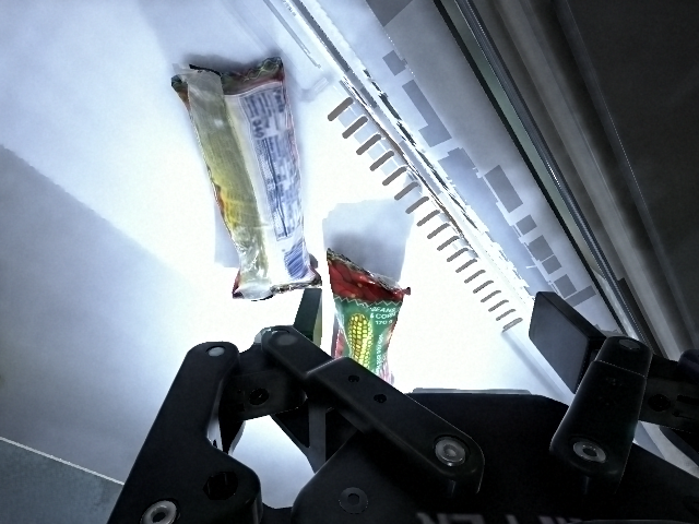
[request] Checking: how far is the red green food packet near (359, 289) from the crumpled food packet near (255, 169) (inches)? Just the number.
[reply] 4.7
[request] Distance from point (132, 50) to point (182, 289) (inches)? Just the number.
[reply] 6.9
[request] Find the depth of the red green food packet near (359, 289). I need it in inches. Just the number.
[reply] 11.9
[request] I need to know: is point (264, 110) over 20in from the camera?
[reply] No
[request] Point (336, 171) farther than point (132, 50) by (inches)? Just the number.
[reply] 2.2
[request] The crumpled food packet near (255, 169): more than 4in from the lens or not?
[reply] Yes
